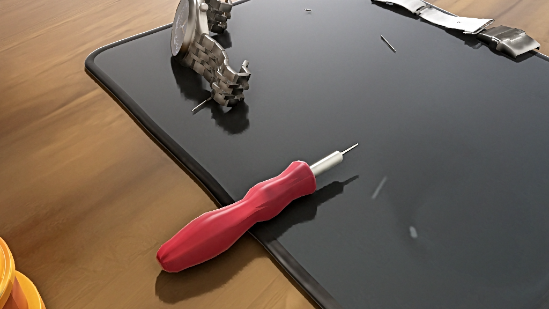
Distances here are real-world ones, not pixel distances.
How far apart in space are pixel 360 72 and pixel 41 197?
0.18 meters

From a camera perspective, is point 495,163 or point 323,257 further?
point 495,163

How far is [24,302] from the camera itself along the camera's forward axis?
18.6 centimetres

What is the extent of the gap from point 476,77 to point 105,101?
8.02 inches

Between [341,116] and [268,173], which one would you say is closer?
[268,173]

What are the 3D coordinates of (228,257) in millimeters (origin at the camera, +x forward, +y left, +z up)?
(218, 18, -40)

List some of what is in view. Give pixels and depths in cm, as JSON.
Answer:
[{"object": "red screwdriver", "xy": [205, 242], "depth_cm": 20.6}, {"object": "silver folding watch clasp", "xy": [435, 17], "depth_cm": 35.8}]

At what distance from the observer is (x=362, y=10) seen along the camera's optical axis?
36.9 centimetres

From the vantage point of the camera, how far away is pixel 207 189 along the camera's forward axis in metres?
0.24

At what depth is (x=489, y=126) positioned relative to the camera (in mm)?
275

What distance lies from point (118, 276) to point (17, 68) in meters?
0.17

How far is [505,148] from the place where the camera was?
0.26 m

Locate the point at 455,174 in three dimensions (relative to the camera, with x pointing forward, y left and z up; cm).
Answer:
(24.9, -8.1, -0.9)

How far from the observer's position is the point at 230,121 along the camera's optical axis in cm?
27.8

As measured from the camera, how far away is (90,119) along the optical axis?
28.5 centimetres

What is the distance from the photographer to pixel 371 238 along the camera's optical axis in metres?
0.22

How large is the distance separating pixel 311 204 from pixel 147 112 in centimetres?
10.4

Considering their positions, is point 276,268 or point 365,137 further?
point 365,137
